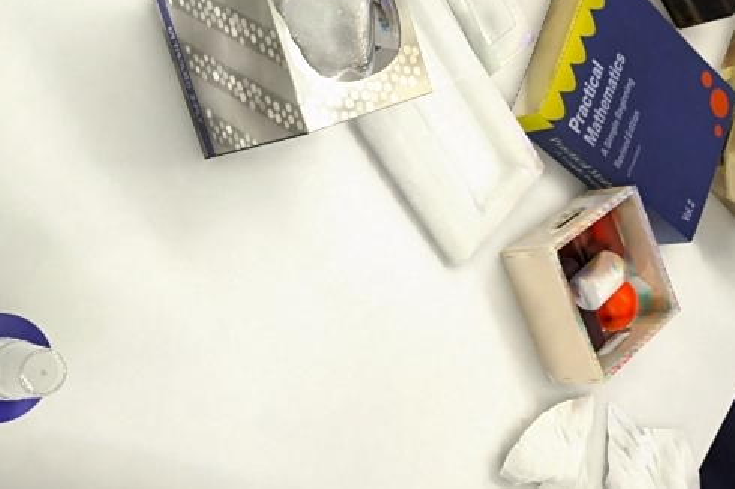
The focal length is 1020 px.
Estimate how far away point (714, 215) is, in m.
1.111
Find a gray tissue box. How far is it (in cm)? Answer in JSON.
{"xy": [332, 18], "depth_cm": 61.5}
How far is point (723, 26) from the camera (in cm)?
116.1
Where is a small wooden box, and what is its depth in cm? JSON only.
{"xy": [557, 333], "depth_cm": 87.8}
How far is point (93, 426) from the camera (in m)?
0.636
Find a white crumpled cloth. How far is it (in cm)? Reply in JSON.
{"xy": [567, 486], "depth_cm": 88.1}
